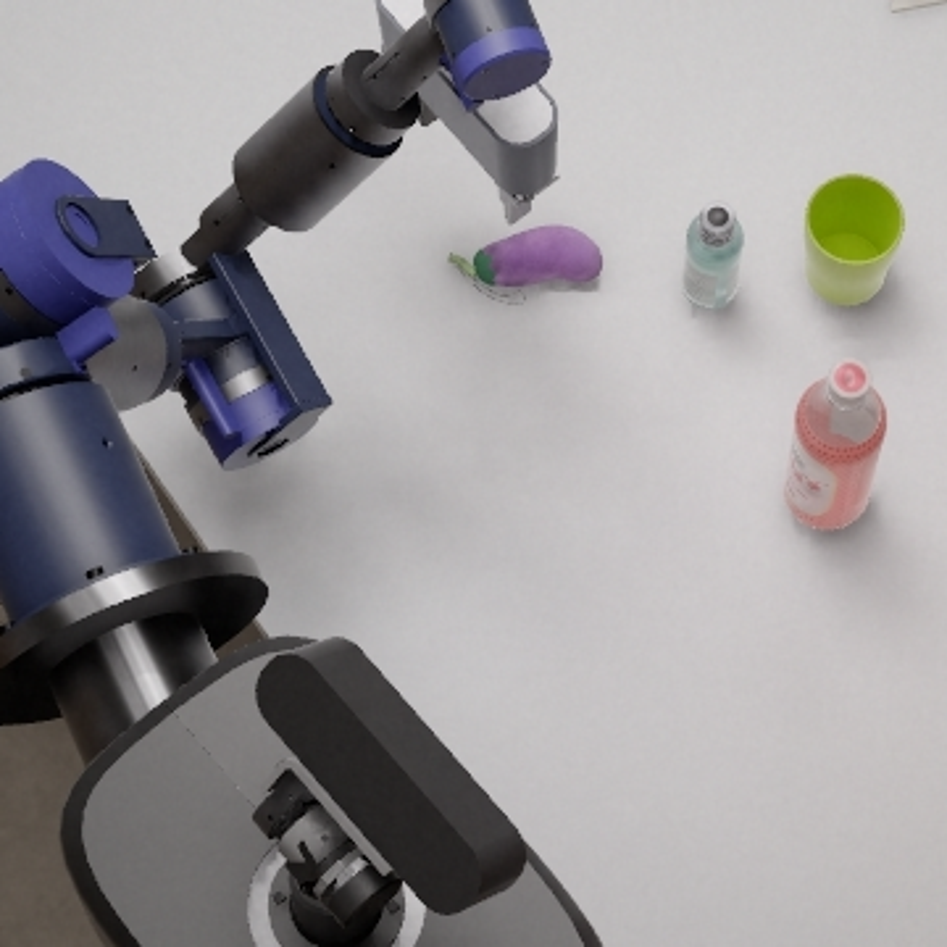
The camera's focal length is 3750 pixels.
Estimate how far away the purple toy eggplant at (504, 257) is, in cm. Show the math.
True size ≈ 11.2 cm
Endpoints: (447, 262), (599, 250)
Apparent size = √((599 - 447)² + (262 - 250)²) = 152 px
Depth = focal length · true size / apparent size = 3750 · 11.2 / 152 = 276.3 cm
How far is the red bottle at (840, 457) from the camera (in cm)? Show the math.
True size ≈ 6.3 cm
Endpoints: (789, 445), (875, 465)
Apparent size = √((875 - 789)² + (465 - 445)²) = 88 px
Depth = focal length · true size / apparent size = 3750 · 6.3 / 88 = 268.5 cm
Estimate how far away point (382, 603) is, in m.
2.650
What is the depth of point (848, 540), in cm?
269.5
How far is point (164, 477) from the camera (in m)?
2.669
